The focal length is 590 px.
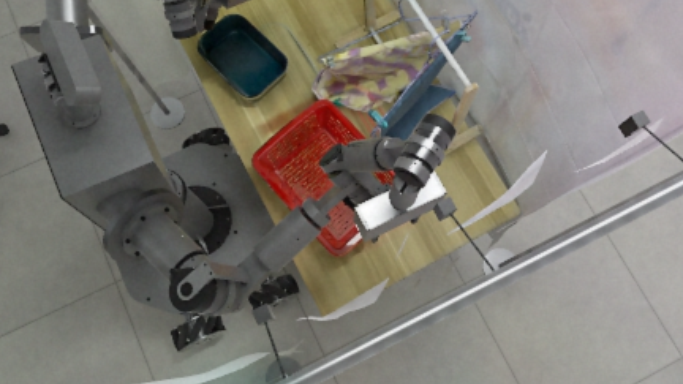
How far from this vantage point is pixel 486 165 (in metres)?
1.607

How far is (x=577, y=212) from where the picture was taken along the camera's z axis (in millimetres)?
2326

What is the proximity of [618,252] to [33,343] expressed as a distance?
2.261 meters

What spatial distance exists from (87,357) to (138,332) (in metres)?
0.201

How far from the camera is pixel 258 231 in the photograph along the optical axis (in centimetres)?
199.6

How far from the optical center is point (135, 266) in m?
1.971

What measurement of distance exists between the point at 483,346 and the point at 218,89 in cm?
134.9

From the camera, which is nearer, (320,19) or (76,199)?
(76,199)

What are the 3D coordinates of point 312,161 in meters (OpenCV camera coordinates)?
(-0.080, -0.083, 1.613)

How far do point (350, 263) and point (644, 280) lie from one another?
1363mm

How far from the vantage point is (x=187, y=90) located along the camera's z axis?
2.468 metres

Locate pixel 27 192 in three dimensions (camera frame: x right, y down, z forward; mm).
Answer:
(-1252, -1, 2364)

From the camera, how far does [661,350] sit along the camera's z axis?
7.197 ft

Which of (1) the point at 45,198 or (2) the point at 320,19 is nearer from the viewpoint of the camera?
(2) the point at 320,19

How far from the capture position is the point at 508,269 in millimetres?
495

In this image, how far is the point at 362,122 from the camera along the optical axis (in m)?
1.640

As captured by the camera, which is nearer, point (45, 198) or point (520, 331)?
point (520, 331)
